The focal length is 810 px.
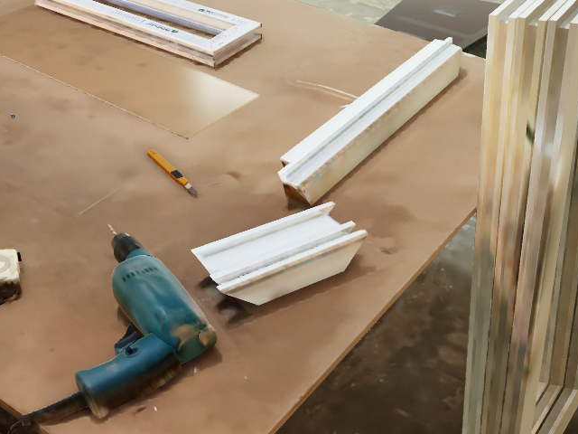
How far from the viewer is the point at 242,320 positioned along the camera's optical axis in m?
1.08

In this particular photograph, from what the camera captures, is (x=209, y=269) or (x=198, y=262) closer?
(x=209, y=269)

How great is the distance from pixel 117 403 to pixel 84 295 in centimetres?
20.8

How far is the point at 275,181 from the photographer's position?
4.414 feet

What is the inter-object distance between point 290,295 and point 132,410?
0.911 ft

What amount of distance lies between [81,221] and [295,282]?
0.35 m

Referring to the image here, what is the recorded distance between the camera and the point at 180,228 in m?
1.24

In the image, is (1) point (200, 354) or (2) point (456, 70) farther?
(2) point (456, 70)

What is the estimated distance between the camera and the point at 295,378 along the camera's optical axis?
1.00 metres

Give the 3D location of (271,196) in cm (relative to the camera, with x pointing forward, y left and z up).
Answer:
(131.0, 2.8, 3.3)

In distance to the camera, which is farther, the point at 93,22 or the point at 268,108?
the point at 93,22

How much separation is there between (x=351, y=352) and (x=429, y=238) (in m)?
0.91

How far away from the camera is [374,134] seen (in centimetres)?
142.4

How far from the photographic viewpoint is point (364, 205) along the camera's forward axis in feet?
4.27

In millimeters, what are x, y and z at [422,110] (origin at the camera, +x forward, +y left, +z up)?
(1556, -256, 204)

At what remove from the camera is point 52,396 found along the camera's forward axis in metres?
0.97

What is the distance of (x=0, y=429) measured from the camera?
1869 millimetres
